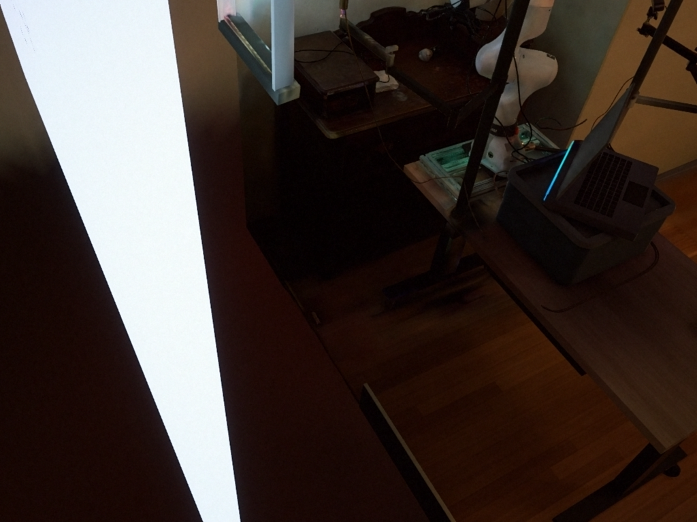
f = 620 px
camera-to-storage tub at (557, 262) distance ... 1.86 m.
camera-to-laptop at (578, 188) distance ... 1.84 m.
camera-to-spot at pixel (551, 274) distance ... 1.90 m.
